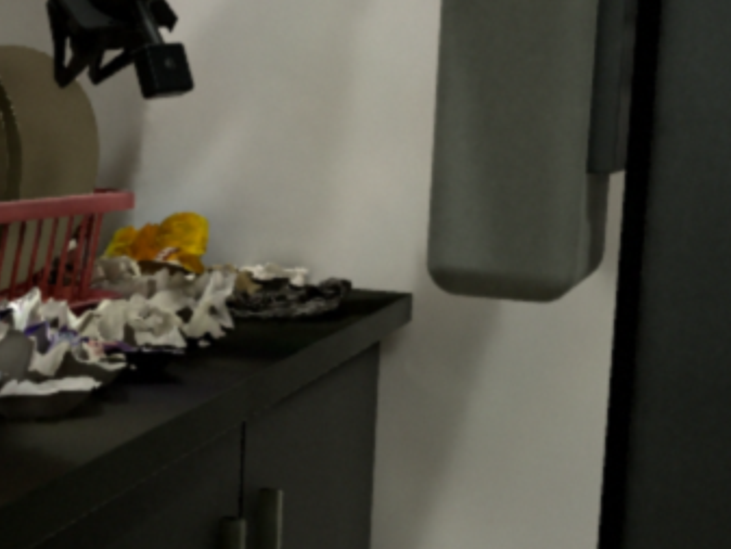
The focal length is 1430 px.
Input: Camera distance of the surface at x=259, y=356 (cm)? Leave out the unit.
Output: 115.3
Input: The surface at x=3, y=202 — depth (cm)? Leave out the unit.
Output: 110.1
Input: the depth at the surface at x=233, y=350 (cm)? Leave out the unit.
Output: 117.6
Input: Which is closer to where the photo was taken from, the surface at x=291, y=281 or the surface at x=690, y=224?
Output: surface at x=690, y=224
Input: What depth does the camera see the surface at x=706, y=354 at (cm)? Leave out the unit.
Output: 86.1
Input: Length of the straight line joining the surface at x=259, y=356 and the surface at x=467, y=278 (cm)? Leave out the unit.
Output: 33.0
